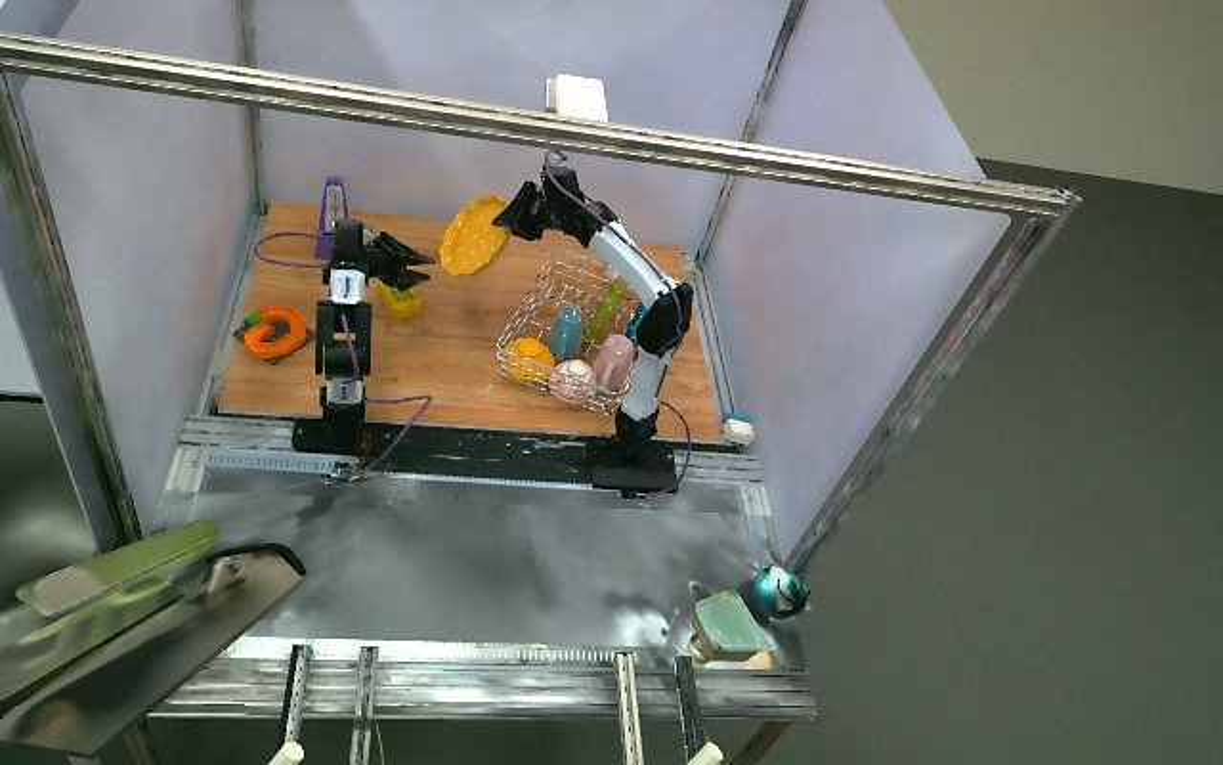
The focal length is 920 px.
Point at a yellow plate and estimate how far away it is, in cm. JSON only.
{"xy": [472, 249], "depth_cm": 195.2}
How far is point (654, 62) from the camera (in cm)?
218.6
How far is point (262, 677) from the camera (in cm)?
155.0
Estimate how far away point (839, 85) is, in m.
1.872
